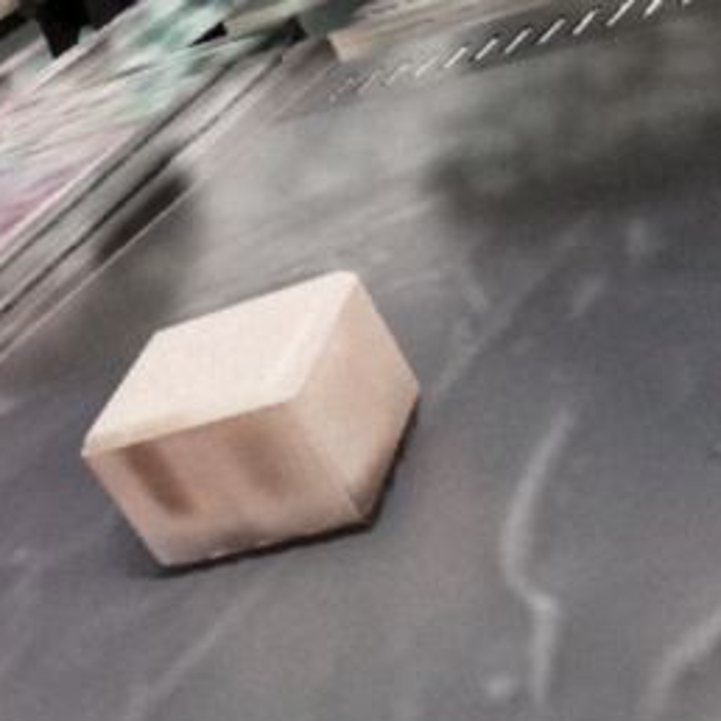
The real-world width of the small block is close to five centimetres.
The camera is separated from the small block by twenty centimetres.
